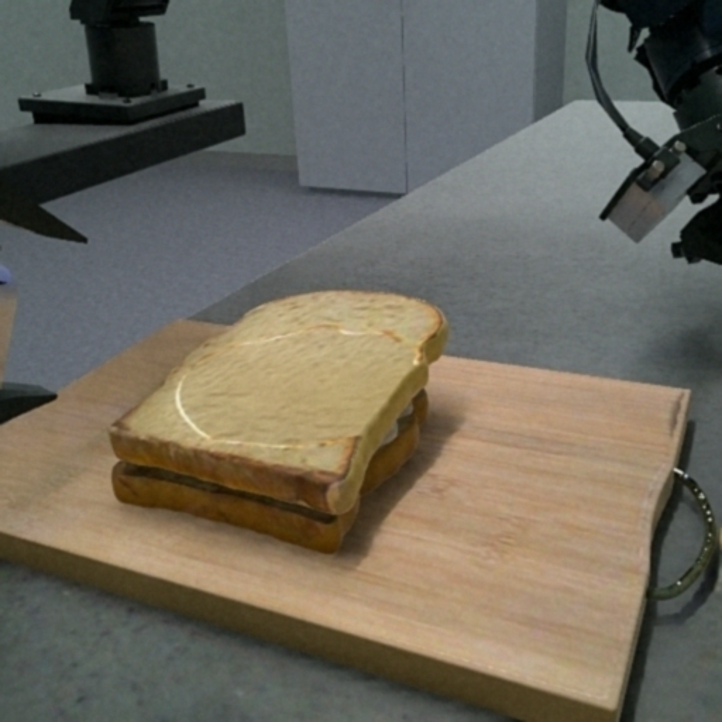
**How far is the spot at (657,540) from me, looking through this camera? In inches, please.**
It's 14.3 inches away.

**Range to the bread slice seen at (278,392)? In inches, please.**
It's 14.9 inches away.

**Quick one: depth of the spot at (643,109)? In inches, please.**
The camera is 53.5 inches from the spot at (643,109).

